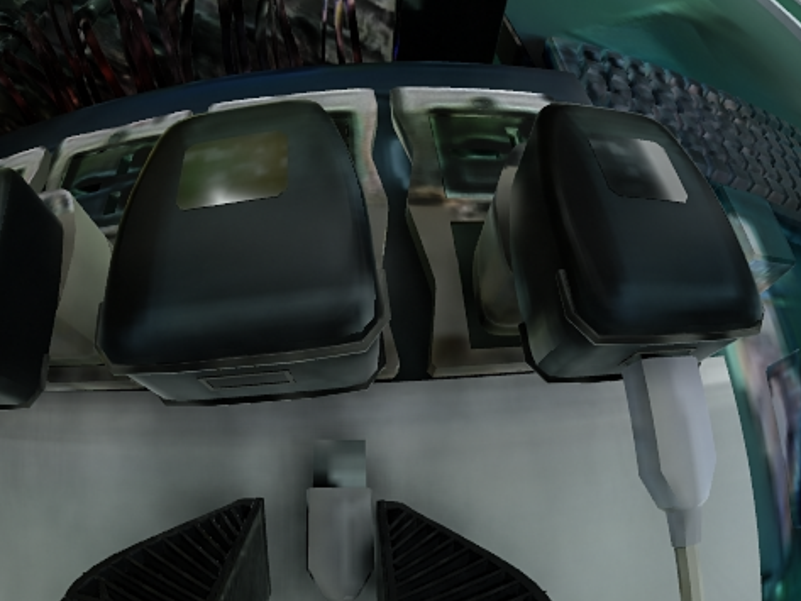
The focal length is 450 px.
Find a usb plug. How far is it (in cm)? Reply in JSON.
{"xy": [341, 567], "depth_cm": 8.6}
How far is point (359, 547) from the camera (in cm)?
8.9
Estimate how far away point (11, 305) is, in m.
0.069
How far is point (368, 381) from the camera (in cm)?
7.6
